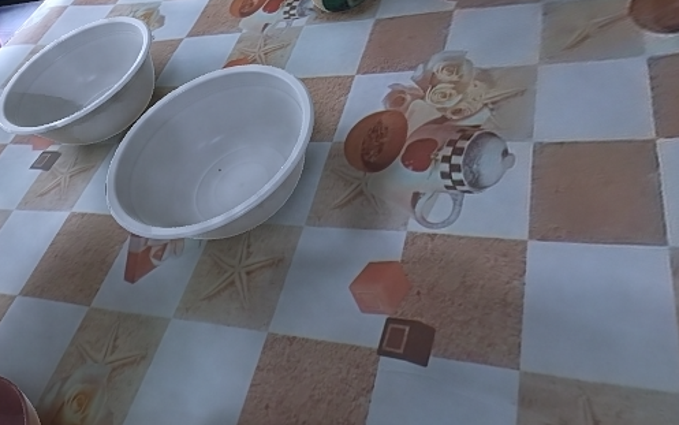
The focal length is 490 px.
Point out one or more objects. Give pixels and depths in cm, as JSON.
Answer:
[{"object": "white bowl", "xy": [228, 172], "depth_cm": 34.3}]

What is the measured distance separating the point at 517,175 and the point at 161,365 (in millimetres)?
223

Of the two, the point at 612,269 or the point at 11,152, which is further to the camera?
the point at 11,152

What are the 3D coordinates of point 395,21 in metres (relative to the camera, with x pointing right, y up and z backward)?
(0.046, 0.153, -0.385)

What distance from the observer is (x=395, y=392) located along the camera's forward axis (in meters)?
0.224

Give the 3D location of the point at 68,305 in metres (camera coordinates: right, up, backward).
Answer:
(-0.170, -0.059, -0.322)

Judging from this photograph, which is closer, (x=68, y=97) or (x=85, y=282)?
(x=85, y=282)

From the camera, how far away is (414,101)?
327mm

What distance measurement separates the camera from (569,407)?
0.652 ft

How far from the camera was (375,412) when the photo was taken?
22.3 cm

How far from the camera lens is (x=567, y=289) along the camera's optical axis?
226mm

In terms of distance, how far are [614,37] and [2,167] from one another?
493mm

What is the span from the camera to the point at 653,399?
0.189m

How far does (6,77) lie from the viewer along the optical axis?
1.700 feet

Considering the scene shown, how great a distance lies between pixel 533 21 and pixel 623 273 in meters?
0.202

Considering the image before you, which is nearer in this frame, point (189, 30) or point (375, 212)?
point (375, 212)

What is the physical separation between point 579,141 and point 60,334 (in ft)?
1.082

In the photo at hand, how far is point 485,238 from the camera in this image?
25.3 centimetres
